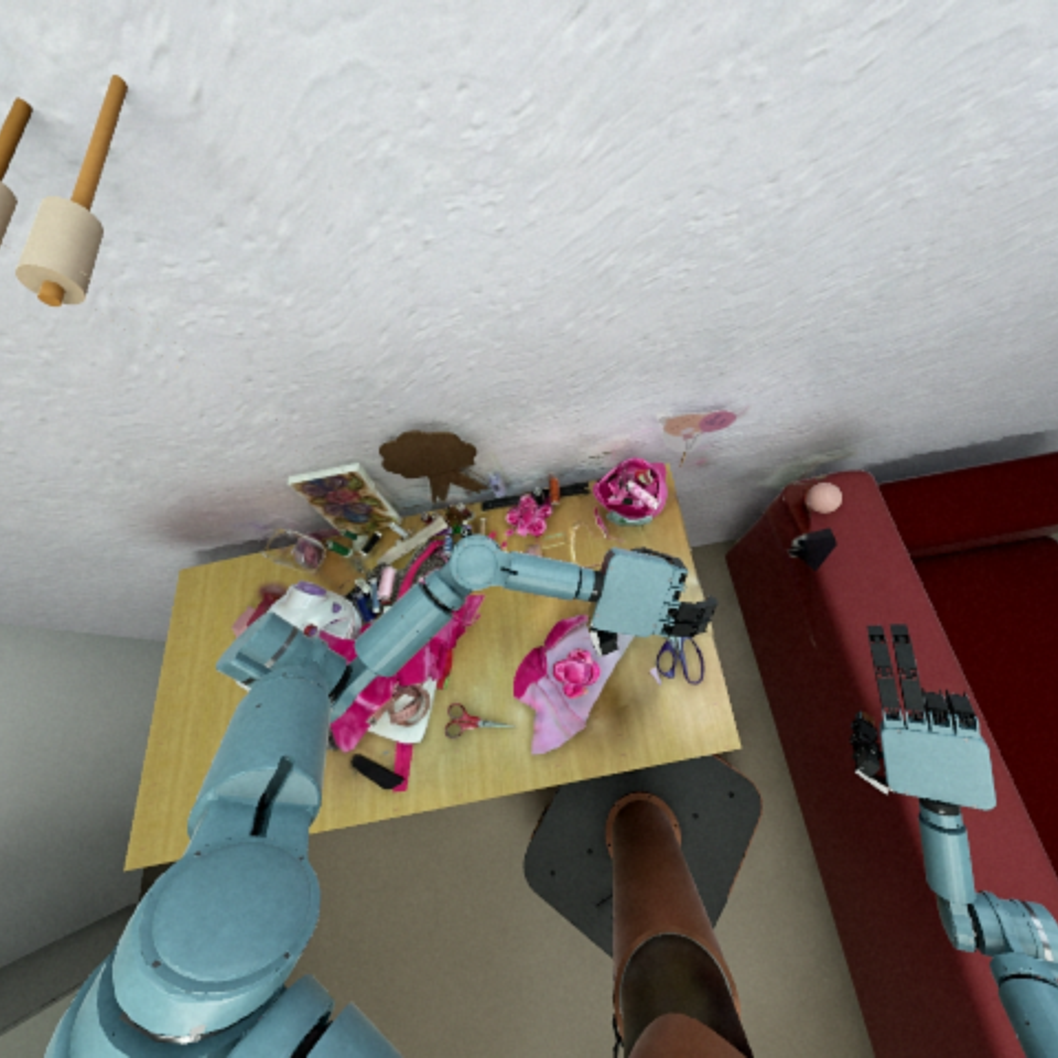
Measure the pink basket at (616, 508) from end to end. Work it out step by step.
Actual size ≈ 13.3 cm
Edge pixels: (593, 492), (667, 492)
Size in pixels = 667 − 593 = 74 px
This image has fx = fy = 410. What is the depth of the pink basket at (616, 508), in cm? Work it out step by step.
Distance = focal length × actual size / size in pixels = 410 × 13.3 / 74 = 73.7 cm
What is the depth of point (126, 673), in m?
1.462
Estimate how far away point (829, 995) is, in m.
1.123
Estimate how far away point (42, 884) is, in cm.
115.2
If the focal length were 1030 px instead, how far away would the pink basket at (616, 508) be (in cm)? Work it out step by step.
Distance = focal length × actual size / size in pixels = 1030 × 13.3 / 74 = 185.1 cm
